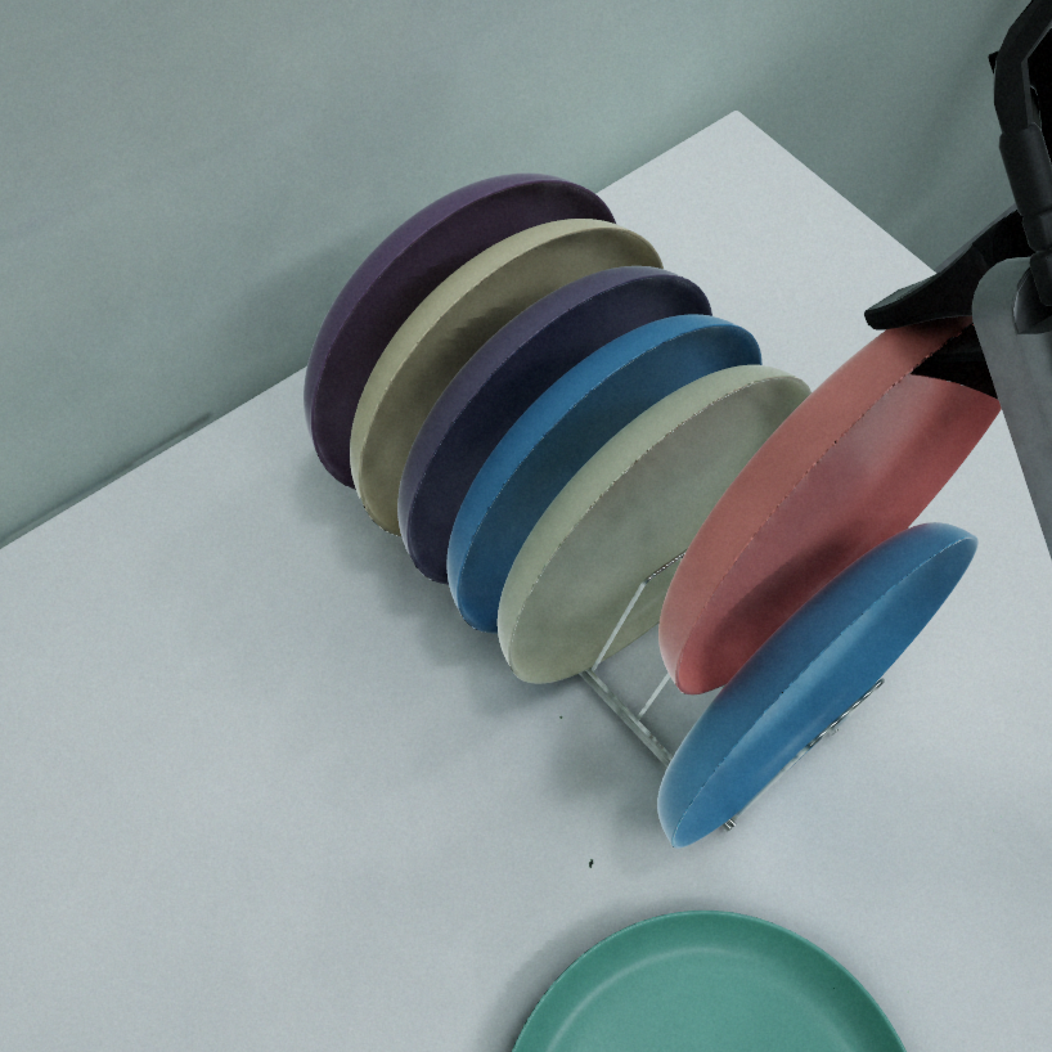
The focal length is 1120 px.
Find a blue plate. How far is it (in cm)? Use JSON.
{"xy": [745, 747], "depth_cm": 57.8}
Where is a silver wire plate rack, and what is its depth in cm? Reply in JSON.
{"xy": [623, 711], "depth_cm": 59.5}
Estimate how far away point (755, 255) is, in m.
0.795
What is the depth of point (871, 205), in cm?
135.5
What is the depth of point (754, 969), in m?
0.540
